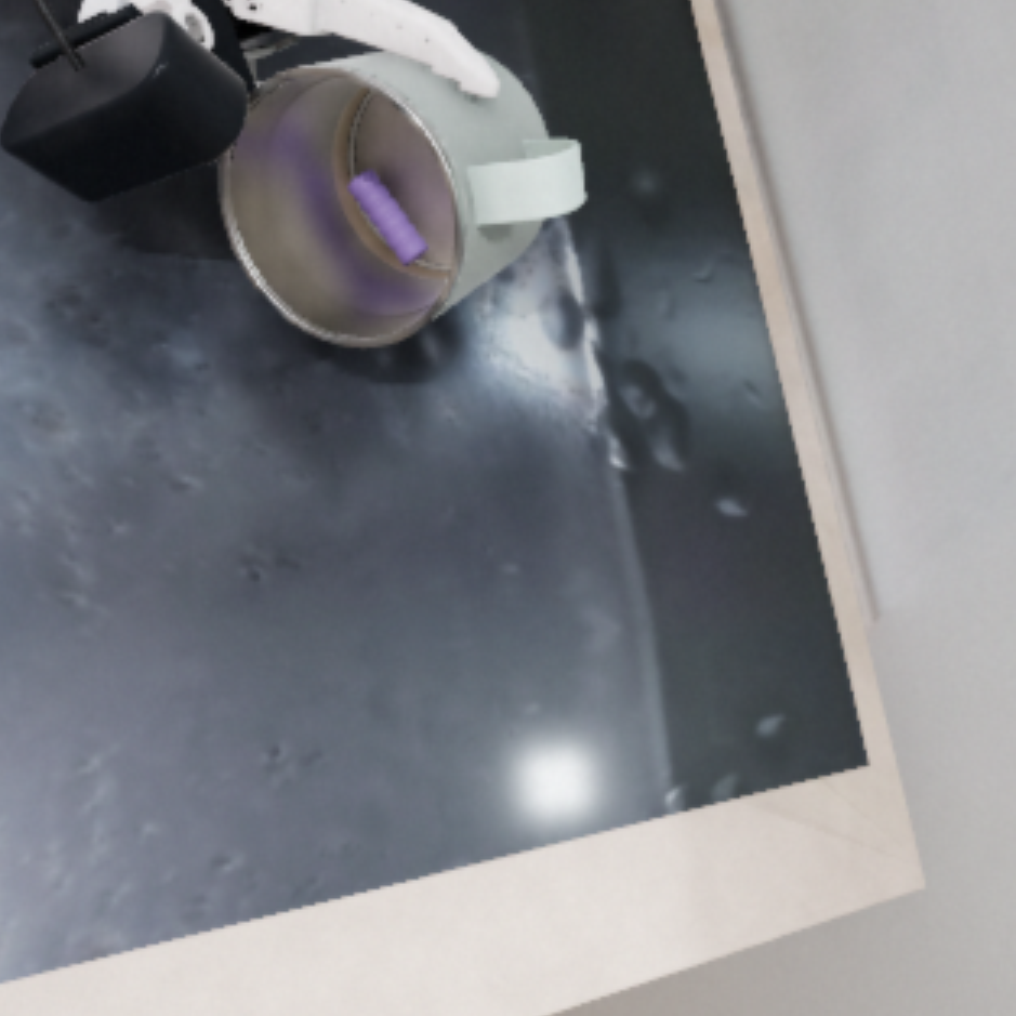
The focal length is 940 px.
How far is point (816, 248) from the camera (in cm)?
46.5
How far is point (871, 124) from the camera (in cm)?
42.5
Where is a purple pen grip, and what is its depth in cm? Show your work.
Pixel: (407, 245)
Opposite edges: (357, 175), (417, 259)
Size in pixels = √((417 − 357)² + (259 − 175)²) = 103 px
Actual size ≈ 3.8 cm
Distance = focal length × actual size / size in pixels = 940 × 3.8 / 103 = 34.7 cm
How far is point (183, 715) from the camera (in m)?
0.333
